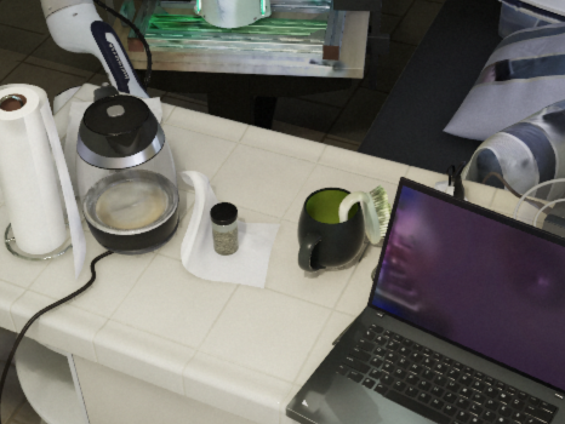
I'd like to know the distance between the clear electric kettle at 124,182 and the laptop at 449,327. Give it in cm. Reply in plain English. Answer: Estimated: 52 cm.
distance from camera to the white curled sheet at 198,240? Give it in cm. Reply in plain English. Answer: I'd say 159 cm.
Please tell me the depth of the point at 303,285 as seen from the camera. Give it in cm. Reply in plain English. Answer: Its depth is about 155 cm.
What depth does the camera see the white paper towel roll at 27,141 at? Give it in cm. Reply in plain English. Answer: Looks like 145 cm.
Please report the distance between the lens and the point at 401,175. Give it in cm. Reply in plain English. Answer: Looks like 173 cm.
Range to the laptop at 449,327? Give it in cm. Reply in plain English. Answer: The depth is 143 cm.
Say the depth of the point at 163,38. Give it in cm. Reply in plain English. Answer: I'd say 237 cm.
